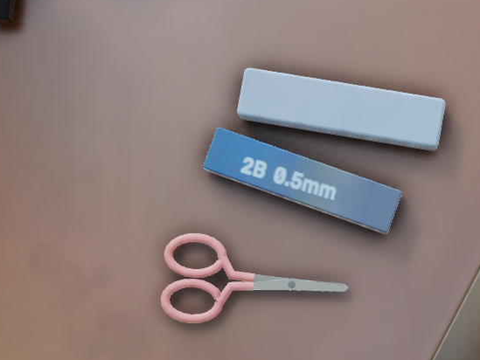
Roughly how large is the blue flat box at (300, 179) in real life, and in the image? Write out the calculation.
Physical size ≈ 10.2 cm
Endpoints: (209, 147), (394, 213)
Size in the image = √((394 - 209)² + (213 - 147)²) = 196 px
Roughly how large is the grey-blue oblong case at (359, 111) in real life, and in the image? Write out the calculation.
Physical size ≈ 10.6 cm
Endpoints: (240, 92), (441, 125)
Size in the image = √((441 - 240)² + (125 - 92)²) = 204 px
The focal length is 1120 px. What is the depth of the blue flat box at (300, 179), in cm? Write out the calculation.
Depth = focal length × physical size / size in the image = 1120 × 10.2 / 196 = 58.3 cm
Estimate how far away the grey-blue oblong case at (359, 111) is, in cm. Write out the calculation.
Depth = focal length × physical size / size in the image = 1120 × 10.6 / 204 = 58.2 cm
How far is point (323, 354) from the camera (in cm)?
58.3
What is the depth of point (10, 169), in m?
0.607
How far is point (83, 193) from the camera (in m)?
0.602
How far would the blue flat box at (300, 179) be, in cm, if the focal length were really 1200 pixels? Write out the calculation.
Depth = focal length × physical size / size in the image = 1200 × 10.2 / 196 = 62.4 cm
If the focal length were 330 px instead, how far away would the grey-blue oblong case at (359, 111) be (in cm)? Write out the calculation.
Depth = focal length × physical size / size in the image = 330 × 10.6 / 204 = 17.1 cm
